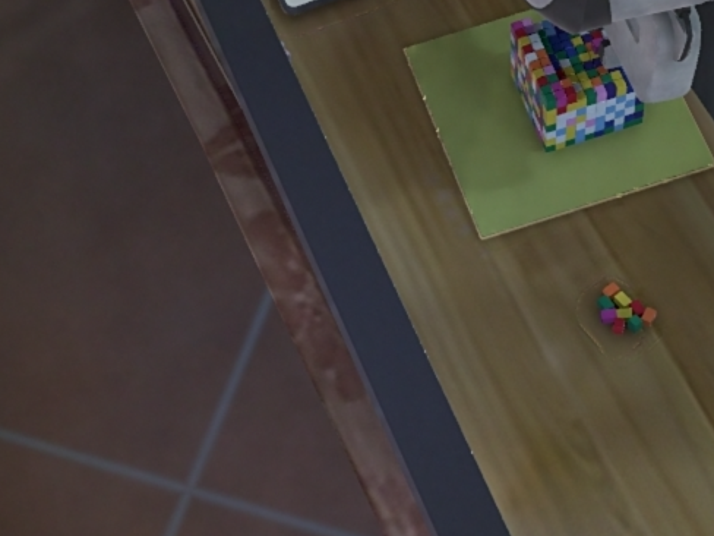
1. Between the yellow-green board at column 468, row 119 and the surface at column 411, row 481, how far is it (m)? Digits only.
0.59
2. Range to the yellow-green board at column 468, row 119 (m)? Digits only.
1.37
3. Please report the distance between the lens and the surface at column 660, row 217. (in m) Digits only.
1.32
